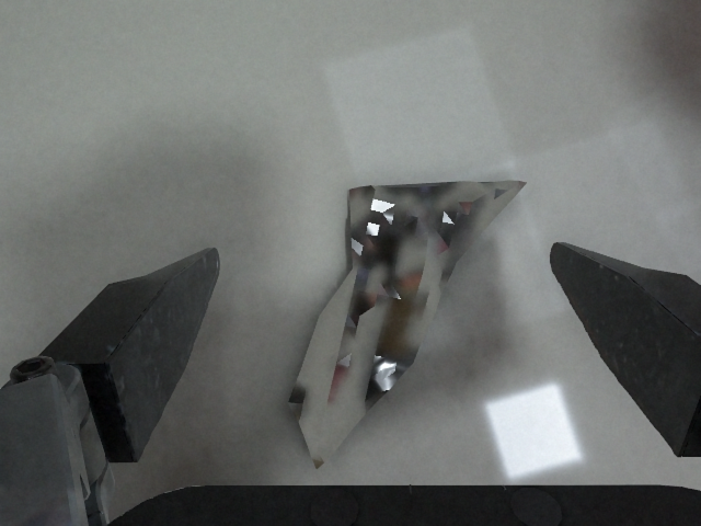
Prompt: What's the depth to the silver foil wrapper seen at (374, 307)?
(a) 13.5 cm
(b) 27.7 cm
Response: a

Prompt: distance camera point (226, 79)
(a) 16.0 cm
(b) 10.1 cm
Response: a

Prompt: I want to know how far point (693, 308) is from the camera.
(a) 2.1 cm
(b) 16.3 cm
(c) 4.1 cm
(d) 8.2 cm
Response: d

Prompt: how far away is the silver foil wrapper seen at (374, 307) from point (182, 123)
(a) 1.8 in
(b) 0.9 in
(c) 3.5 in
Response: c

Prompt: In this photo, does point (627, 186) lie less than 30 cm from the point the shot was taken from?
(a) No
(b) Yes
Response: b

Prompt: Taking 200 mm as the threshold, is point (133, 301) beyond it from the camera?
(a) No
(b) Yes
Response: a

